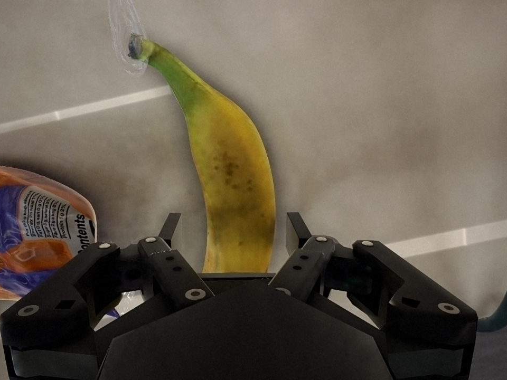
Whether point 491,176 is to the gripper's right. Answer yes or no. yes
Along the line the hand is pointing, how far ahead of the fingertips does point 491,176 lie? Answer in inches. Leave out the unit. 0.6
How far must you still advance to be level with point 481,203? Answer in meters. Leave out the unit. 0.015
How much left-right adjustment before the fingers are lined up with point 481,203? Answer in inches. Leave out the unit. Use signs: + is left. -6.1
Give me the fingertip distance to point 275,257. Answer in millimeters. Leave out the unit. 39
